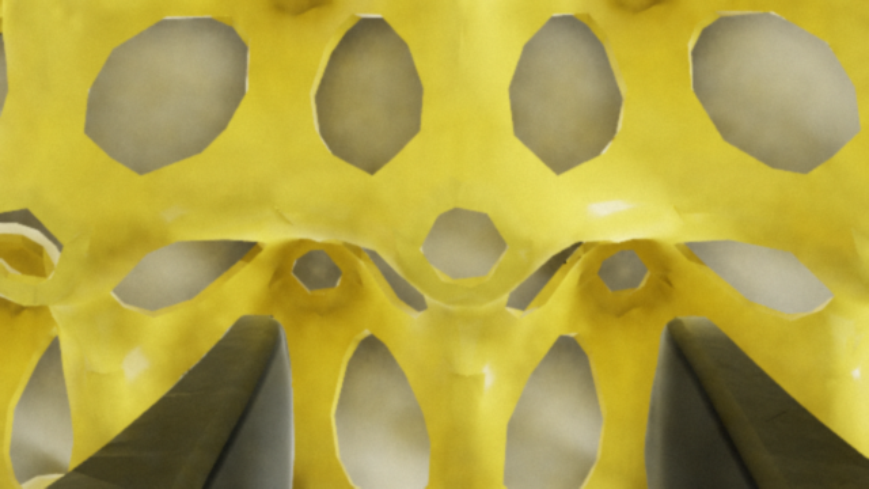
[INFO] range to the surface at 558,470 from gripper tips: 2.4 in.
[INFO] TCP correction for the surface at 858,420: 2.0 in right and 0.4 in down.
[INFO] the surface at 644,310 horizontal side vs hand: Right.
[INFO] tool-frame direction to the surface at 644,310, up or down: Down.
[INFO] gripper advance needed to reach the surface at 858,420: 0.3 in.
